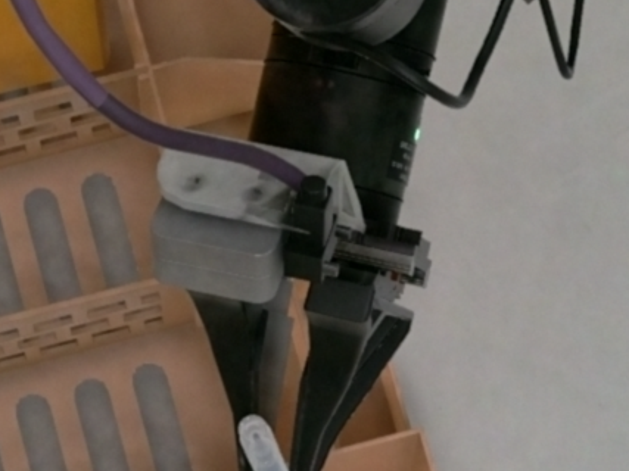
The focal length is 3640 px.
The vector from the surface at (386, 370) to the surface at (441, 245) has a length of 0.2 feet.
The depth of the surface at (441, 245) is 4.7 feet.
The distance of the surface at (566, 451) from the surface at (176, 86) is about 0.7 feet.
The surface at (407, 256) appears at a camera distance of 3.9 feet.
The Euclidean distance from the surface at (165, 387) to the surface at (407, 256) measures 0.8 feet.
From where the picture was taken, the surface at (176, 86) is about 4.6 feet away.
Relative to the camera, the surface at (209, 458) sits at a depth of 4.6 feet.
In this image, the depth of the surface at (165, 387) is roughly 4.7 feet.
